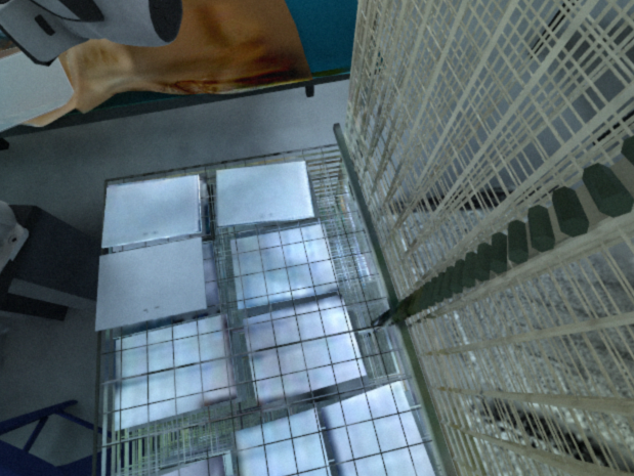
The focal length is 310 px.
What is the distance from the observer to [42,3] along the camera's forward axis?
0.31 metres

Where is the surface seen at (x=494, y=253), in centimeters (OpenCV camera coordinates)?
(15.4, 1.4, 26.6)

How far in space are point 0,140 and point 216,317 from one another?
1.66m

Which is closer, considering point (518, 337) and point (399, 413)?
point (518, 337)

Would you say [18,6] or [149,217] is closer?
[18,6]

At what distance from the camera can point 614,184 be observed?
16.2 cm

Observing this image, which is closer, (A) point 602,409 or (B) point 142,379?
(A) point 602,409

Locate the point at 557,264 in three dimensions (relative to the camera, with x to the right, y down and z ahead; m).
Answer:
(0.218, 0.024, 0.278)

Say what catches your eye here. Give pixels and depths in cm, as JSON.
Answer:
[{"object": "white sheet", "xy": [150, 207], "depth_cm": 76.7}, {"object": "wire rack", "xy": [604, 224], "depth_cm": 19.5}]

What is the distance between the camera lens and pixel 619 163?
19.3 cm

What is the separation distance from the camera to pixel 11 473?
2.182 ft

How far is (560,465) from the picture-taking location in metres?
0.28

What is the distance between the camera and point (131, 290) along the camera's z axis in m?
0.69

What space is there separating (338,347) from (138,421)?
0.43m

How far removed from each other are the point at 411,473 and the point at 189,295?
0.57 meters

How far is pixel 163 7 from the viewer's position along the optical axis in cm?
34.2

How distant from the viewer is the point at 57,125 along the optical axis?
693 mm

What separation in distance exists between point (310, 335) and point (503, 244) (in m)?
0.49
